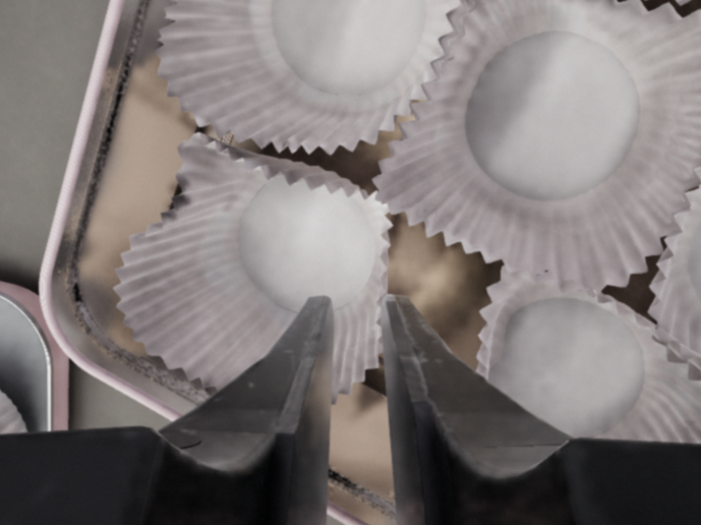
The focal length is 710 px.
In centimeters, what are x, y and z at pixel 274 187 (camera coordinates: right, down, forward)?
(-2.1, -2.1, 19.5)

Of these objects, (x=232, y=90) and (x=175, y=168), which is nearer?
(x=232, y=90)

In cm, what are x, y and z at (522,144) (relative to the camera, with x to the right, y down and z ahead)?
(4.2, -2.9, 17.4)

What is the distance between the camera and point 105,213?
0.562 feet

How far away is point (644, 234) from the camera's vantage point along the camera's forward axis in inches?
5.91

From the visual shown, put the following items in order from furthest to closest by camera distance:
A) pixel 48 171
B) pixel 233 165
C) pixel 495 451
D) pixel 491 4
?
pixel 48 171, pixel 233 165, pixel 491 4, pixel 495 451

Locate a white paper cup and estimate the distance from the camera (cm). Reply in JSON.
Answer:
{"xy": [630, 71], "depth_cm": 16.3}

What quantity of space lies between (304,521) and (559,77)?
0.399 ft

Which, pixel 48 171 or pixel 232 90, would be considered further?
pixel 48 171

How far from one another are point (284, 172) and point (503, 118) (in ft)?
0.19

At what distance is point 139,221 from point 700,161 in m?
0.14

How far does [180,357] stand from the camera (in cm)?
17.7

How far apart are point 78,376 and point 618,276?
172 mm

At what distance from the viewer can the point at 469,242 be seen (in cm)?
15.4

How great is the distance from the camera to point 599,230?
165mm

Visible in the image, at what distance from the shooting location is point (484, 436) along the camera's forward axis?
0.256 feet

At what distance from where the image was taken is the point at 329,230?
194 millimetres

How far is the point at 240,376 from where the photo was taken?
10.1 centimetres
